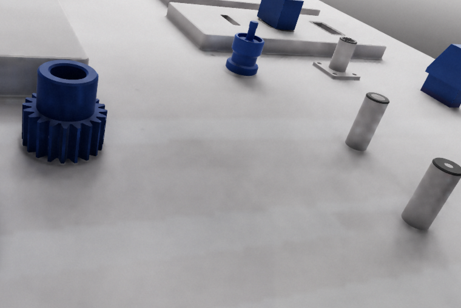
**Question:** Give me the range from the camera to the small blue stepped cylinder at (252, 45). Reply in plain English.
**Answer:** Around 7.5 in.

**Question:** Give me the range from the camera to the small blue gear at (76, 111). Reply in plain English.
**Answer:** Around 4.5 in.

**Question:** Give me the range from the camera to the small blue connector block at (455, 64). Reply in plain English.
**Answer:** Around 8.2 in.

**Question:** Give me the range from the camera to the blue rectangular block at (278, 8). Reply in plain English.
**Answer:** Around 9.3 in.

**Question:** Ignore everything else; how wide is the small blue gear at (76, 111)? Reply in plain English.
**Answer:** Just about 0.9 in.

